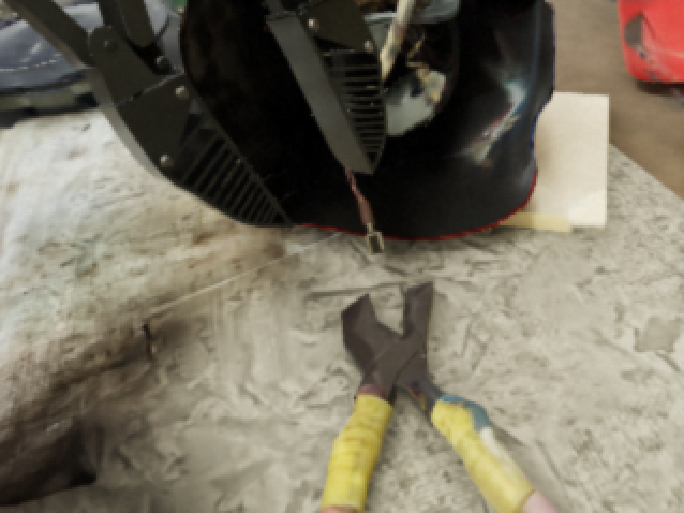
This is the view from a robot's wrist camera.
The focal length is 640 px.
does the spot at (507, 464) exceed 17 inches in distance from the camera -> No.
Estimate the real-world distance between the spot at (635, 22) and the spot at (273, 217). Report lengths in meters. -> A string stretched from the spot at (635, 22) to the spot at (273, 217) would measure 0.377 meters.
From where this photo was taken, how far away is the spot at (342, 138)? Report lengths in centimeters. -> The spot at (342, 138) lies at roughly 25.6 centimeters from the camera.
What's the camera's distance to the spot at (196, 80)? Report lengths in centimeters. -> In this image, the depth of the spot at (196, 80) is roughly 39.1 centimeters.
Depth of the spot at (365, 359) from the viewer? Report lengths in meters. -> The distance between the lens and the spot at (365, 359) is 0.318 meters.
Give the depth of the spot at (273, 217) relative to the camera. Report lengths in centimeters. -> The estimated depth of the spot at (273, 217) from the camera is 23.9 centimeters.
